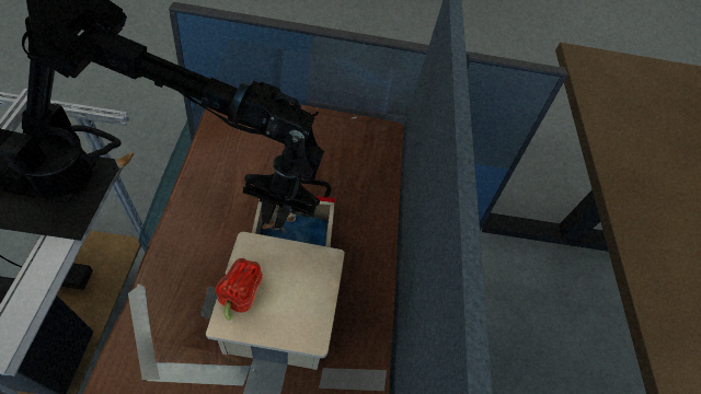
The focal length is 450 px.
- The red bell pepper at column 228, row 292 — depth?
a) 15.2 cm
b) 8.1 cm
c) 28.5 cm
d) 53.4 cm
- d
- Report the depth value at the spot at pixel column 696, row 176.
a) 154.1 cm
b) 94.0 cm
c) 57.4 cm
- b
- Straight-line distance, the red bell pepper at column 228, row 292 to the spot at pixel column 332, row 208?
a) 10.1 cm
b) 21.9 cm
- b
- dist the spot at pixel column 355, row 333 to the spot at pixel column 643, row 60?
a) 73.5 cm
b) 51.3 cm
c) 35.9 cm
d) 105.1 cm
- d
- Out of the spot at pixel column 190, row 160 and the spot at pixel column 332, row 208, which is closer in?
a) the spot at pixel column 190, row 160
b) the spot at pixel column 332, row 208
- b
